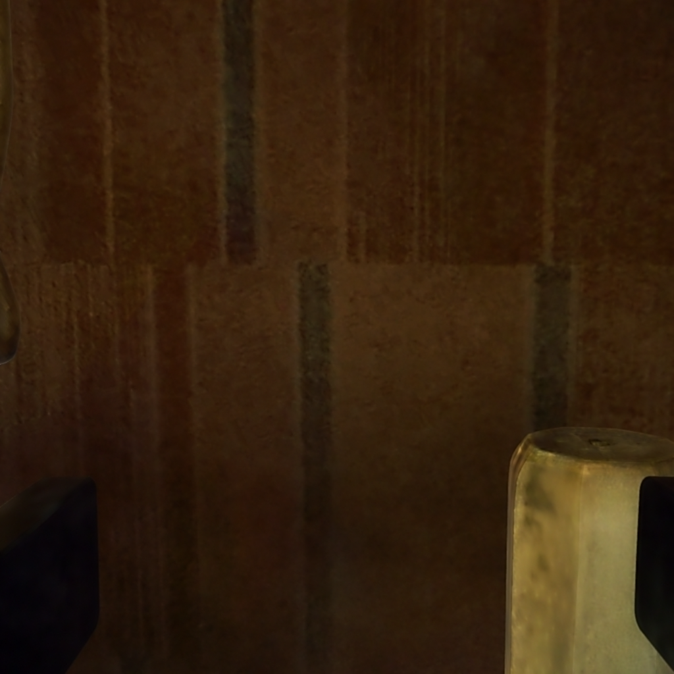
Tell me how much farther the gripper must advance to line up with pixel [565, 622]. Something like 0.8in.
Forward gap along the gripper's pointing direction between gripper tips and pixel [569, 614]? It's 0.8in.
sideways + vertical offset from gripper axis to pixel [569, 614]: It's 1.5in right and 1.0in down.
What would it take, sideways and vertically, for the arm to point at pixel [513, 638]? Correction is 1.2in right and 1.4in down.
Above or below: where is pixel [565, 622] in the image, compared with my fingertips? Pixel [565, 622] appears below the fingertips in the image.
